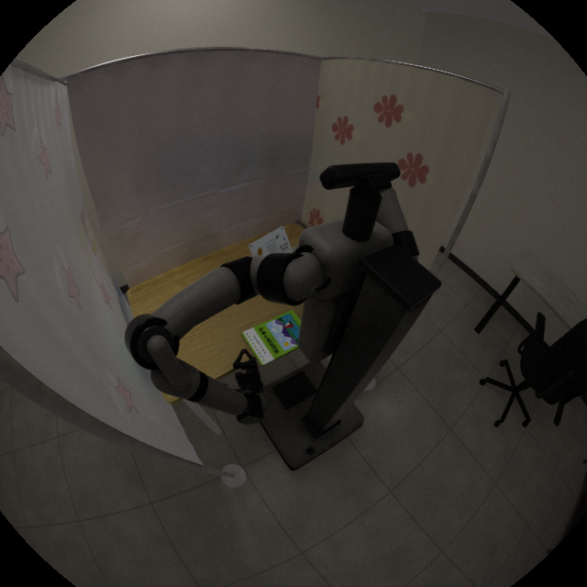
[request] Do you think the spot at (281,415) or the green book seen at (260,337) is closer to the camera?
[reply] green book seen at (260,337)
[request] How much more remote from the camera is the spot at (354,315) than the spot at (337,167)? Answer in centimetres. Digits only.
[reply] 15.3
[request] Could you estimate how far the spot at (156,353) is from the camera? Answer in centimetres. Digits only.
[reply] 33.5
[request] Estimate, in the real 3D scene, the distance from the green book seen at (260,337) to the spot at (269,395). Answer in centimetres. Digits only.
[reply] 55.5
